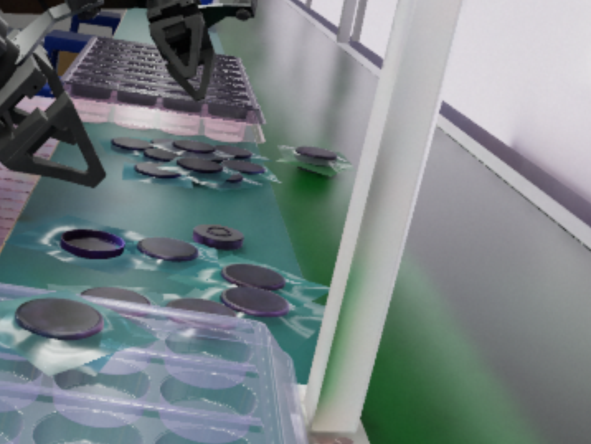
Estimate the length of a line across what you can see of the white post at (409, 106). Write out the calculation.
Real size ≈ 4.3 cm
Edge pixels: (375, 97), (438, 114)
Apparent size = sqrt((438 - 375)^2 + (114 - 97)^2) = 65 px
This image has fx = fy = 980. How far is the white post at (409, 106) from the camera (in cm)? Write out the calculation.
Distance = focal length * real size / apparent size = 980 * 4.3 / 65 = 64.8 cm
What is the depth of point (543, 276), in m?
1.112
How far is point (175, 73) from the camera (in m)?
1.284
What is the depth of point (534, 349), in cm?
89.6
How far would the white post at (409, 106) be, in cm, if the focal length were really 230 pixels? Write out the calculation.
Distance = focal length * real size / apparent size = 230 * 4.3 / 65 = 15.2 cm
